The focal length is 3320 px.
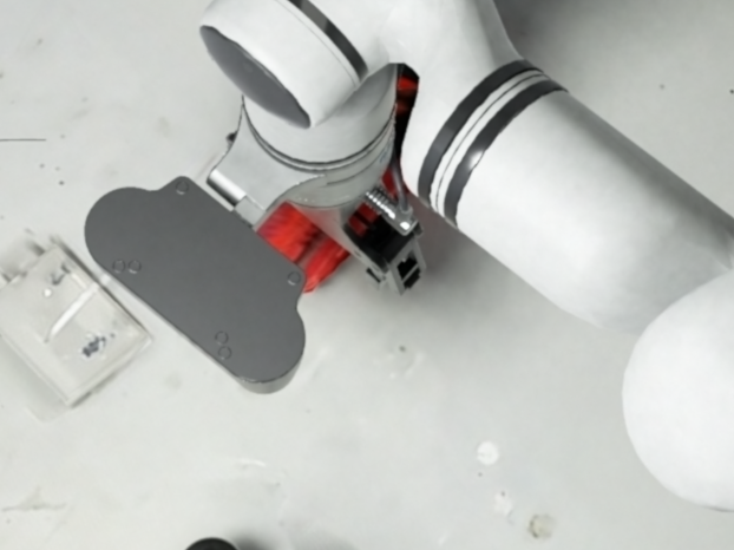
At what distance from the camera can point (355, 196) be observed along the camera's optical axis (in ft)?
4.282

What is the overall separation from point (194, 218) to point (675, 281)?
0.777ft

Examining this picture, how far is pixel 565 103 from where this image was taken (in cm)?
108.6

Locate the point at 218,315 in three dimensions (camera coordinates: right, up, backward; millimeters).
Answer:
(-55, -15, -1234)

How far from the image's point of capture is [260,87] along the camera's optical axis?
43.85 inches

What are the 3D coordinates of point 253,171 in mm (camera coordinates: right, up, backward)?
(-43, 39, -1251)

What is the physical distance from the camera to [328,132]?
118.7 centimetres

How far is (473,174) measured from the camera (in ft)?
3.537

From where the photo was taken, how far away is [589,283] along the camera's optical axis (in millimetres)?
1066

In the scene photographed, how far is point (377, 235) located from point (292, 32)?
0.972ft

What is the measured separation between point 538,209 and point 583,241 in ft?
0.061

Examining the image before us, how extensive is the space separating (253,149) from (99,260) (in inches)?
2.83

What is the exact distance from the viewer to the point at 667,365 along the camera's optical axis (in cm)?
101.1

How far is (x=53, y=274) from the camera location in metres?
1.459

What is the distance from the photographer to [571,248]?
1.064m

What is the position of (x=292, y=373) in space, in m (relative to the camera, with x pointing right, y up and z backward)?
(-0.028, -0.037, -1.238)

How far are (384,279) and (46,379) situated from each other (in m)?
0.155
